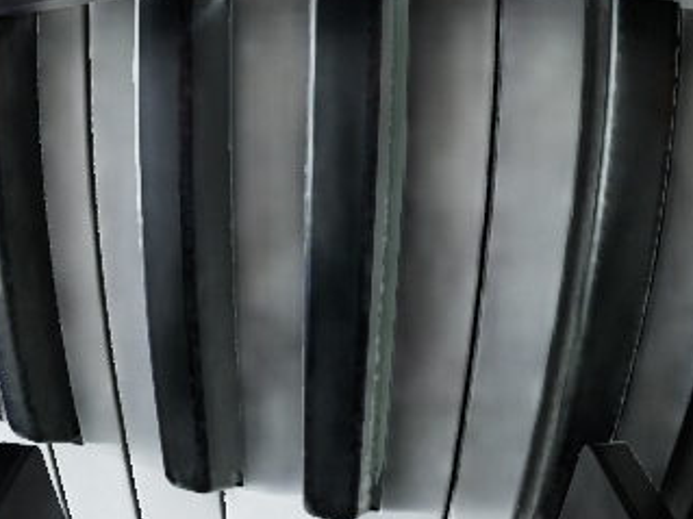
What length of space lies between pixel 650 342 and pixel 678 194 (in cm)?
2.5

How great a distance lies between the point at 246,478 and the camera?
0.377 feet

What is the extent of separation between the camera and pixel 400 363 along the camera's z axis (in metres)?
0.10

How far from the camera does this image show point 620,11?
0.07 m

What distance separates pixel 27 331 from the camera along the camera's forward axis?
10.7 centimetres

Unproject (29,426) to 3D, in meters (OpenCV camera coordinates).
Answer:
(-0.068, 0.036, 0.111)

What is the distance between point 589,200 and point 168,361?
7.2 centimetres

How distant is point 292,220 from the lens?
96 mm

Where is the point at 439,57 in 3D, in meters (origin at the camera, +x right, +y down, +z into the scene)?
(0.014, -0.030, 0.083)

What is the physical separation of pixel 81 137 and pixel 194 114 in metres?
0.03

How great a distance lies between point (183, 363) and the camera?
3.76 inches

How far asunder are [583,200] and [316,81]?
43mm

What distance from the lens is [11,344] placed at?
0.346 ft

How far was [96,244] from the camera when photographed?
0.11 m

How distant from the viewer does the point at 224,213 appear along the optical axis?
0.10 meters

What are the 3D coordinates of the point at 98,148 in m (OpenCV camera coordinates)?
(-0.045, -0.020, 0.100)
